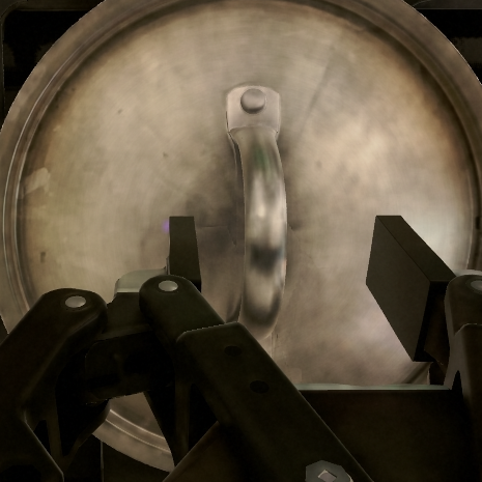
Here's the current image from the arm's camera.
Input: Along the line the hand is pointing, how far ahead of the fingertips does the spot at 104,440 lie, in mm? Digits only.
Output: 25
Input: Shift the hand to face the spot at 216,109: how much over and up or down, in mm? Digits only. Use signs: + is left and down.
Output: 15, -25
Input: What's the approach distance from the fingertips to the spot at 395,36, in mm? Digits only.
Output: 76
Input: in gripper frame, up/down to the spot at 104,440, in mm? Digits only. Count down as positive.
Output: 96
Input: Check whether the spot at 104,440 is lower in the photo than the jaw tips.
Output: yes
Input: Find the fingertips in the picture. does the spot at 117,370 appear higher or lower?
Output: lower
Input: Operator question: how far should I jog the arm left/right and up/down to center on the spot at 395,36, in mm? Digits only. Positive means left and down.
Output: -51, -47
